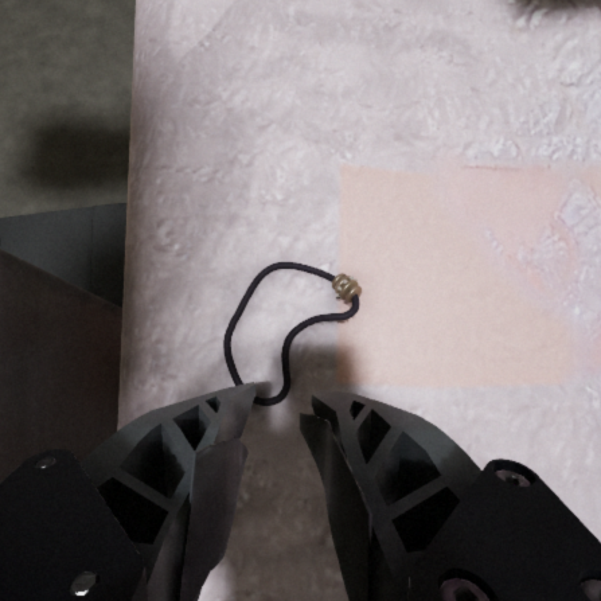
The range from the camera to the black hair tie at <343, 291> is 16.2 cm.
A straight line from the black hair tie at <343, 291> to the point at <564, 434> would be 11.4 cm long.
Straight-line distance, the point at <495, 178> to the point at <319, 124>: 9.2 cm.
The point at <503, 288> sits 17.6 cm from the camera.
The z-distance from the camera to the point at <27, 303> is 18.5 cm.
